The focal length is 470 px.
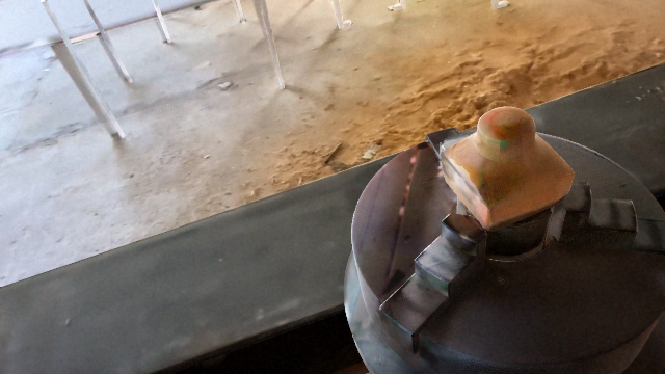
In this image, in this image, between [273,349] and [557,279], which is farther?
[273,349]

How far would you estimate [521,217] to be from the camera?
0.248 meters

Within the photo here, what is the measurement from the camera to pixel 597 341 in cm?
22.3

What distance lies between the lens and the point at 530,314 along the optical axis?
0.238 metres

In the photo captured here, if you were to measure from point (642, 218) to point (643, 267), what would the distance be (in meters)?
0.035

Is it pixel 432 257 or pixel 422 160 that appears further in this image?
pixel 422 160

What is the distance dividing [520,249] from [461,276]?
0.042m

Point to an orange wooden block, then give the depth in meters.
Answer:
(484, 180), 0.238 meters

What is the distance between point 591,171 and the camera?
0.300 m

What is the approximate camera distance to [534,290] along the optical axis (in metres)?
0.247

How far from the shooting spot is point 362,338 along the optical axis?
0.304 metres

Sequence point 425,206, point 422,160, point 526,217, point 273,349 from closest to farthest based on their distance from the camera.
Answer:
point 526,217, point 425,206, point 422,160, point 273,349

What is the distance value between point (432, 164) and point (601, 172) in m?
0.104

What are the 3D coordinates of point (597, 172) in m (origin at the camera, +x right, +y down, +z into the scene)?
(0.167, -0.009, 0.298)

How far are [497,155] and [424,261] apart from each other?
0.066 metres

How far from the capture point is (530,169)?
234 millimetres

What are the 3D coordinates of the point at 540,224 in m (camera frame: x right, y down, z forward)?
(0.112, 0.020, 0.256)

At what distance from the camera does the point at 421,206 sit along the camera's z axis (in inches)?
11.90
